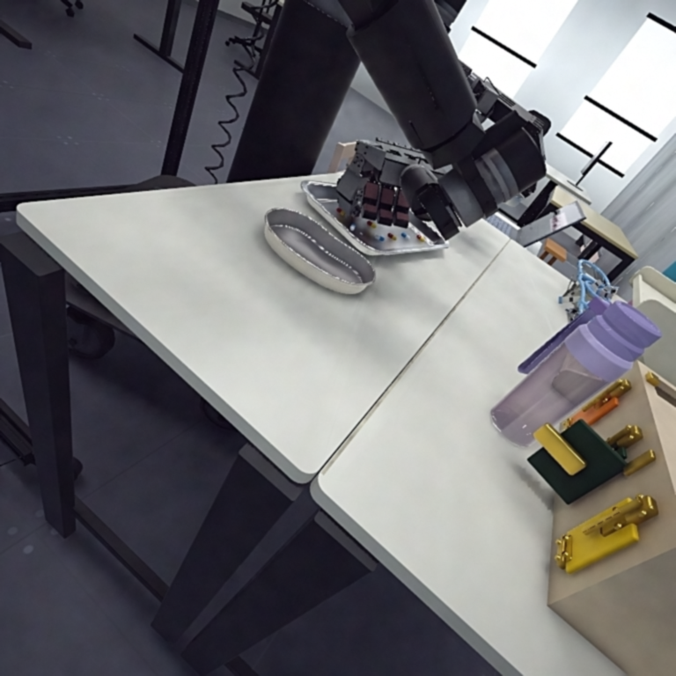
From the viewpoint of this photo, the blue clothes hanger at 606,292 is 100.1 cm away.
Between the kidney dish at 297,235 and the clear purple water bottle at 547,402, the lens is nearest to the clear purple water bottle.
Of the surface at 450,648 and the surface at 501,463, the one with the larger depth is the surface at 450,648.
